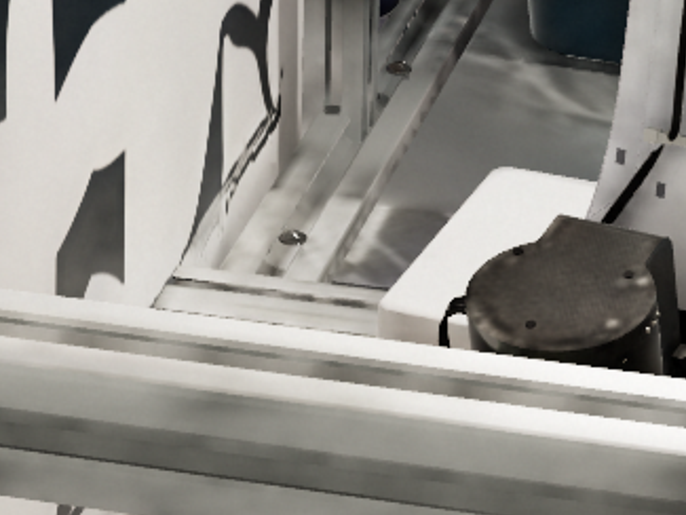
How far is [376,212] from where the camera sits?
1.75m

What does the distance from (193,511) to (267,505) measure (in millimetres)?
15

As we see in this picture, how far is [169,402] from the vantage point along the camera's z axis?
736mm

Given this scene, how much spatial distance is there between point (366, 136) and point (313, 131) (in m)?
0.03

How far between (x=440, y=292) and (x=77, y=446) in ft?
2.64

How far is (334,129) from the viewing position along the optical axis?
1834 millimetres

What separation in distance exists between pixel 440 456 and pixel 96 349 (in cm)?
7.0

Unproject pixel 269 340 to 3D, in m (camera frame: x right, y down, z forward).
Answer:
(-0.014, 0.016, 0.750)

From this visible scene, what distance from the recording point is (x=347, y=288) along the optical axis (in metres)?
1.68

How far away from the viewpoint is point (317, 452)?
2.407 ft

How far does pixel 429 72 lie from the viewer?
6.212 feet

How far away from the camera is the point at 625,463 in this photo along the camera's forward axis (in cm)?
71.7

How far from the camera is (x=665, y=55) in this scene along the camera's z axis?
1287 mm

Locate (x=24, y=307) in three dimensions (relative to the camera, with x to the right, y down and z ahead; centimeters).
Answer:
(-6.1, 1.0, 76.1)

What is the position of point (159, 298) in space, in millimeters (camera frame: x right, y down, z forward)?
(-78, 17, 1673)

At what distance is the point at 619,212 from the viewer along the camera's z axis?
130.2 cm
